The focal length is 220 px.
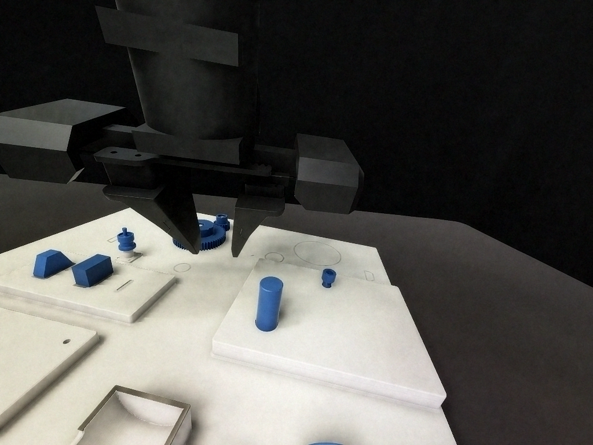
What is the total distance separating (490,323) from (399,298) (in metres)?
0.107

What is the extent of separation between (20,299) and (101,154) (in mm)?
151

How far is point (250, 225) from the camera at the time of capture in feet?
0.460

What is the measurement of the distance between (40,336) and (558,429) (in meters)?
0.333

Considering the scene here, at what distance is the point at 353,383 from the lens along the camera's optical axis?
13.8 cm

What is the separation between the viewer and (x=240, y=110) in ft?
0.349

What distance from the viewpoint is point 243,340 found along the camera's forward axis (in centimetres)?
14.5

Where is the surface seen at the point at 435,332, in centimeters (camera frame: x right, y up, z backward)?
(12.9, -10.2, -20.4)

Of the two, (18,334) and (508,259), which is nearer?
(18,334)

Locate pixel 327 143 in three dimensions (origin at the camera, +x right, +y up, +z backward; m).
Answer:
(0.020, 0.051, -0.142)

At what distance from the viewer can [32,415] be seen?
107mm

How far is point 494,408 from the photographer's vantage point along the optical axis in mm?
149

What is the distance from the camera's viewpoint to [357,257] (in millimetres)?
300

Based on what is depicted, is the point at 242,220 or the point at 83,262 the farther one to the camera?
the point at 83,262

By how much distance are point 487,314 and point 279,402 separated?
245mm

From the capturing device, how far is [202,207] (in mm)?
398

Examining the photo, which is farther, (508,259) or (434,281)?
(508,259)
